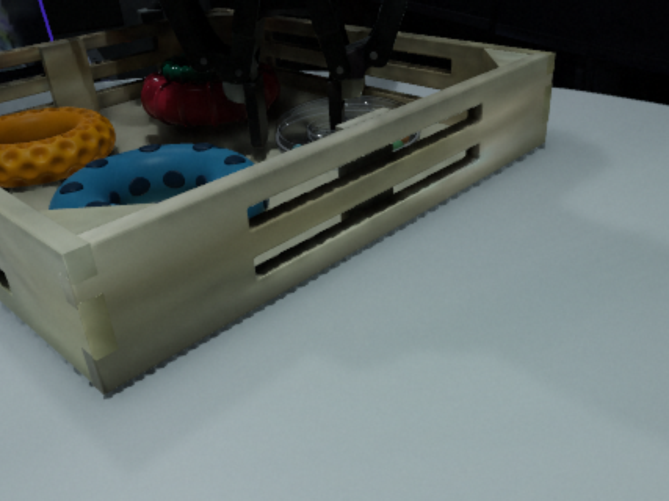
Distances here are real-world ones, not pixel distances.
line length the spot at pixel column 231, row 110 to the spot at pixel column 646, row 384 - 12.1 inches
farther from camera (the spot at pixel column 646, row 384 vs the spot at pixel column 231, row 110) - the spot at pixel column 231, row 110
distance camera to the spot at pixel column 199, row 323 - 9.0 inches
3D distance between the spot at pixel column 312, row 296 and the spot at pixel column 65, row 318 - 3.6 inches
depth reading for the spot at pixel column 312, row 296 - 10.0 inches
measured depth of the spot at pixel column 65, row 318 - 8.1 inches
